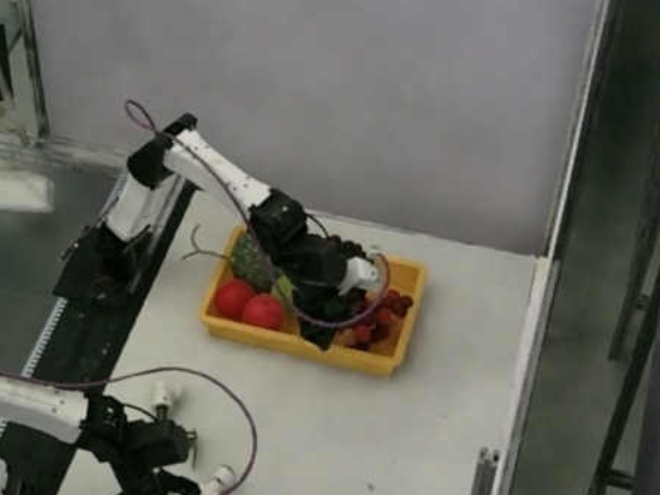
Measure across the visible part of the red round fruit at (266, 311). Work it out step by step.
True size: about 7.3 cm
Opposite edges: (245, 307), (285, 316)
Size in pixels = sqrt((285 - 245)^2 + (316 - 307)^2) = 41 px
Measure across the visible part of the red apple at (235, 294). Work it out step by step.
True size: about 7.5 cm
Opposite edges: (222, 316), (243, 281)
Size in pixels = sqrt((243 - 222)^2 + (316 - 281)^2) = 41 px
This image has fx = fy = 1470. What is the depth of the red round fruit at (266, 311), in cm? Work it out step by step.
Distance = focal length * true size / size in pixels = 1470 * 7.3 / 41 = 261.7 cm
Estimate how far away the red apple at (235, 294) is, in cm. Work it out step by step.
Distance = focal length * true size / size in pixels = 1470 * 7.5 / 41 = 268.9 cm
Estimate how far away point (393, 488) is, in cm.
248.0
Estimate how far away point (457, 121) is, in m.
2.691
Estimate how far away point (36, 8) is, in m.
2.749
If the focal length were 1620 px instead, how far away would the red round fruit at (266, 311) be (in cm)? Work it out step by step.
Distance = focal length * true size / size in pixels = 1620 * 7.3 / 41 = 288.4 cm
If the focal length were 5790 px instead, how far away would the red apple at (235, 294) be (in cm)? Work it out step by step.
Distance = focal length * true size / size in pixels = 5790 * 7.5 / 41 = 1059.1 cm
